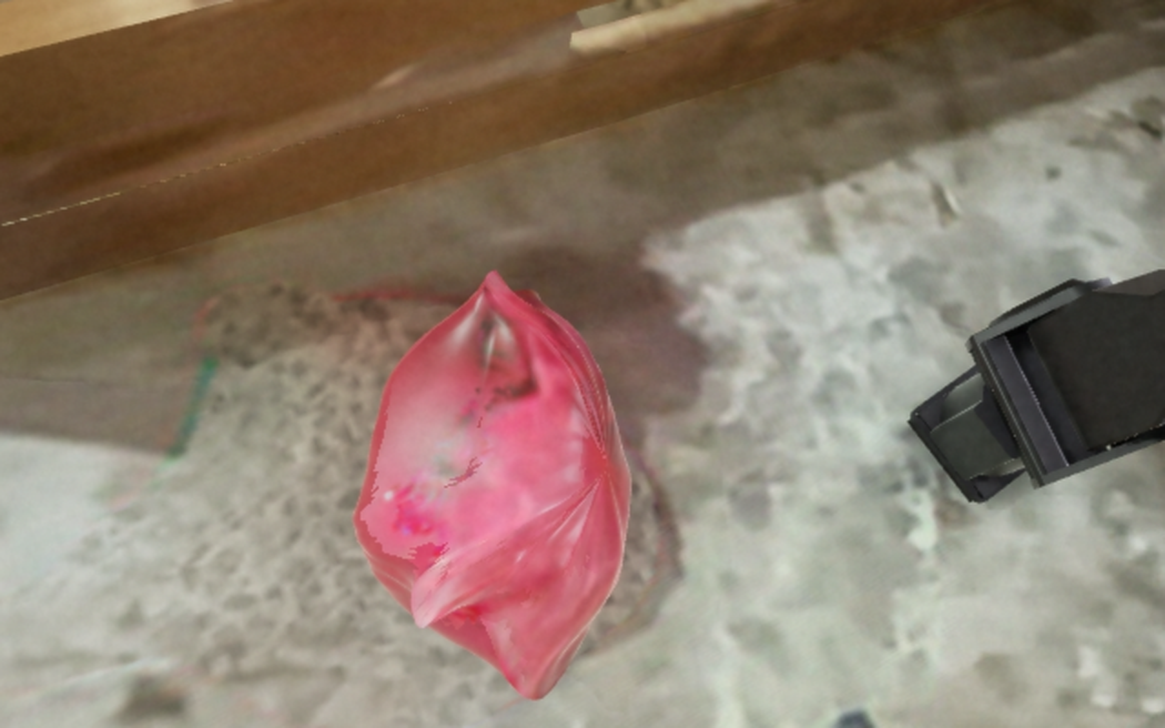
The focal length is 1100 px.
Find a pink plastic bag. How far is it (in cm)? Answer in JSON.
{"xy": [459, 506], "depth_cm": 48.8}
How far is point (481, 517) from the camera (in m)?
0.484
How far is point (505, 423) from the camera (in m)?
0.515
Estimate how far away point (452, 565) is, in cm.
46.8
